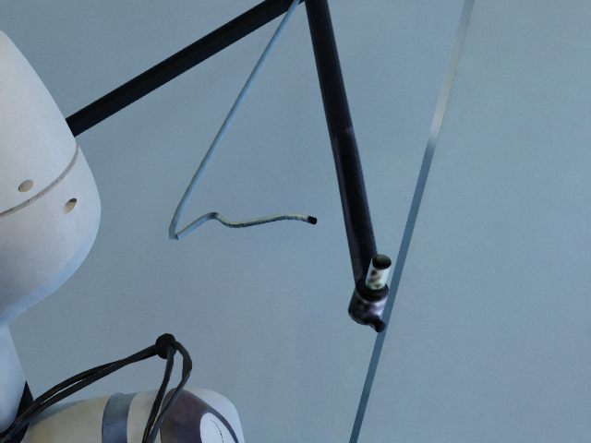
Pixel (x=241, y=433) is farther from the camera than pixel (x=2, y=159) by 0.28 m.
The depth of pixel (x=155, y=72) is 1.80 m.
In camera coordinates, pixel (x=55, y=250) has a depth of 1.08 m.
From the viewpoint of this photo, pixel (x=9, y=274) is 1.09 m away.
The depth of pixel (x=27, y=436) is 1.22 m.
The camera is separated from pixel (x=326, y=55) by 1.67 m.
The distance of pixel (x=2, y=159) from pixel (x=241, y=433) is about 0.38 m.
